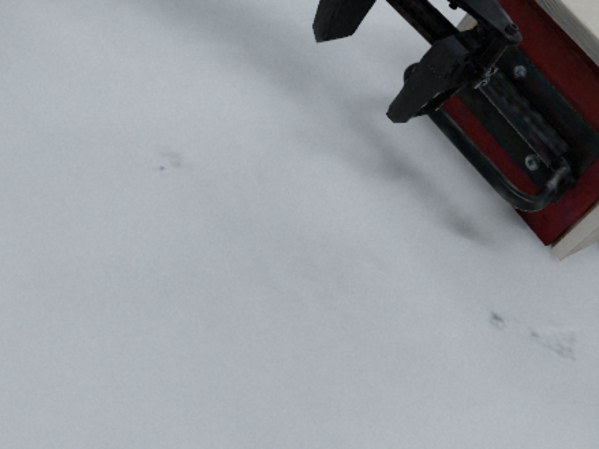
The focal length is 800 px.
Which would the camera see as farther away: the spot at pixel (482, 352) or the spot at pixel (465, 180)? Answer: the spot at pixel (465, 180)
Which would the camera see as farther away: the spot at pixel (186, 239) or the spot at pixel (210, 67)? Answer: the spot at pixel (210, 67)
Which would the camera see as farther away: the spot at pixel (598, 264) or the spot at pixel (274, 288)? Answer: the spot at pixel (598, 264)
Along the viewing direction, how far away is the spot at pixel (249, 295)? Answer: 33.4 centimetres
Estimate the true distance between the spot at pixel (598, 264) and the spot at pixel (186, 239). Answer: 25.0 centimetres
